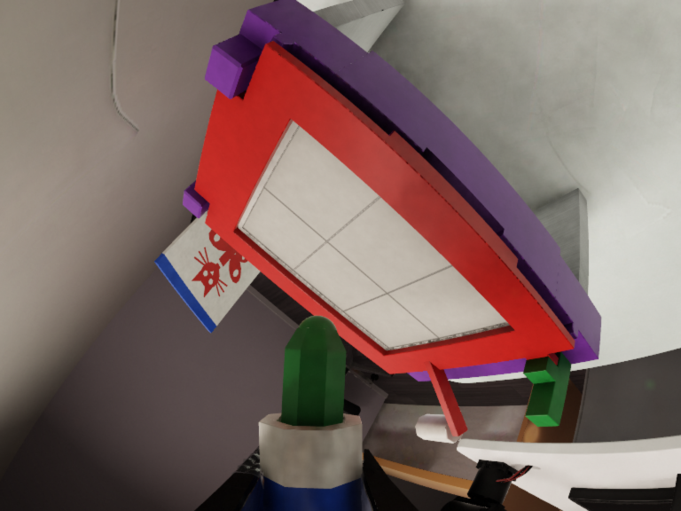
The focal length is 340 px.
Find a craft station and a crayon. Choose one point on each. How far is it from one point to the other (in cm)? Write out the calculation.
Craft station: pixel (555, 330), depth ≈ 10.7 cm
Crayon: pixel (312, 354), depth ≈ 8.6 cm
Offset across the image ≈ 8.8 cm
Depth offset = 10.7 - 8.6 = 2.1 cm
Total distance = √(offset across the image² + depth offset²) = √(8.8² + 2.1²) = 9.0 cm
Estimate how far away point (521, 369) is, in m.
0.152
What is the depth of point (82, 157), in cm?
59.8
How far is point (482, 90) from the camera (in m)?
0.176
